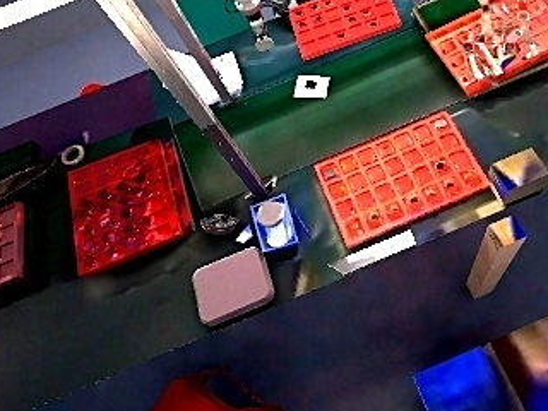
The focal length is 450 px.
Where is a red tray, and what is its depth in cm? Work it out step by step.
Location: (129, 185)
Edges: (74, 225), (172, 188)
Apparent size = sqrt((172 - 74)**2 + (225 - 188)**2) = 105 px
Real size ~ 33.5 cm
Distance = focal length * real size / apparent size = 450 * 33.5 / 105 = 143.6 cm
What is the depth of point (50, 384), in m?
1.330
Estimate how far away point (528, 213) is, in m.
2.076
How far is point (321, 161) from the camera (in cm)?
153.4
